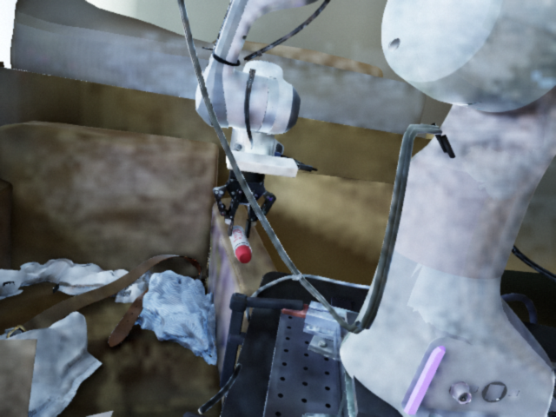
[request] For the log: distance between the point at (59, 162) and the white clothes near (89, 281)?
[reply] 35.4 centimetres
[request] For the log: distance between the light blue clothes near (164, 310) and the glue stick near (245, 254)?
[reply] 30.6 centimetres
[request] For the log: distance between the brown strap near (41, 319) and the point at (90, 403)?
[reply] 23.9 centimetres
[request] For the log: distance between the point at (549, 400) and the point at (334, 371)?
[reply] 21.2 centimetres
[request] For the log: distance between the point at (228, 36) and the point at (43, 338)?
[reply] 66.1 centimetres
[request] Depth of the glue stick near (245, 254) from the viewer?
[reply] 77.1 centimetres
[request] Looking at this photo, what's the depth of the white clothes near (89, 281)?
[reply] 107.1 centimetres
